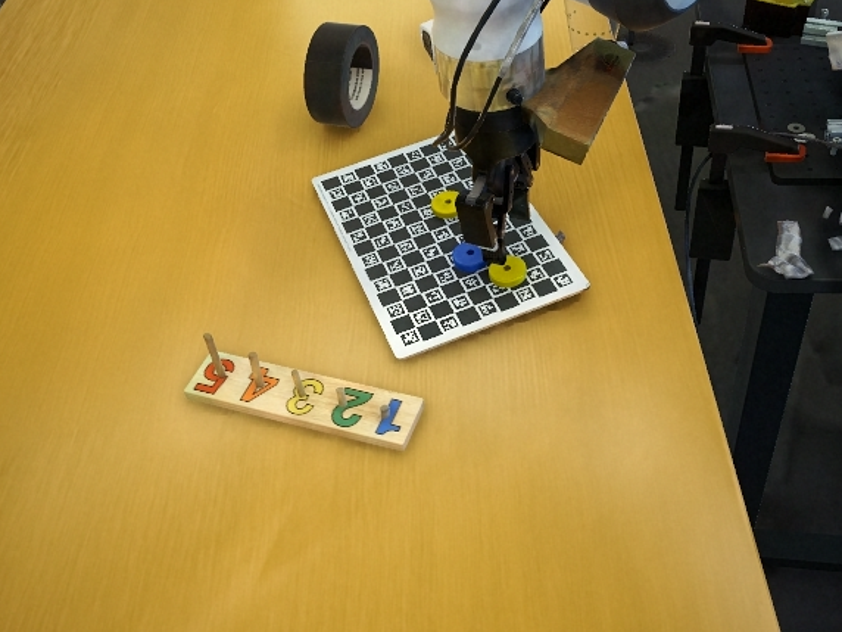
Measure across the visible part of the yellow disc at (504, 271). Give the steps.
Real size ≈ 3.7 cm
Edge pixels: (488, 271), (526, 271)
Apparent size = 526 − 488 = 38 px
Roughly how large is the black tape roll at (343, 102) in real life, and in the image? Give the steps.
Real size ≈ 11.8 cm
Edge pixels: (335, 125), (346, 23)
Apparent size = √((346 − 335)² + (125 − 23)²) = 103 px
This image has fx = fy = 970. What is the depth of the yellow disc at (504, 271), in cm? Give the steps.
Depth = focal length × real size ÷ apparent size = 970 × 3.7 ÷ 38 = 94.4 cm
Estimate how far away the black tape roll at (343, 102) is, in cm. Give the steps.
Depth = focal length × real size ÷ apparent size = 970 × 11.8 ÷ 103 = 111.1 cm
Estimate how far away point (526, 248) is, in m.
0.983
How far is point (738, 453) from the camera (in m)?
1.518
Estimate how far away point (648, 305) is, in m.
0.941
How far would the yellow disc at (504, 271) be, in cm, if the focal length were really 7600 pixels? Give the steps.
Depth = focal length × real size ÷ apparent size = 7600 × 3.7 ÷ 38 = 740.0 cm
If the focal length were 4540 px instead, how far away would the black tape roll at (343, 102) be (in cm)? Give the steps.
Depth = focal length × real size ÷ apparent size = 4540 × 11.8 ÷ 103 = 520.1 cm
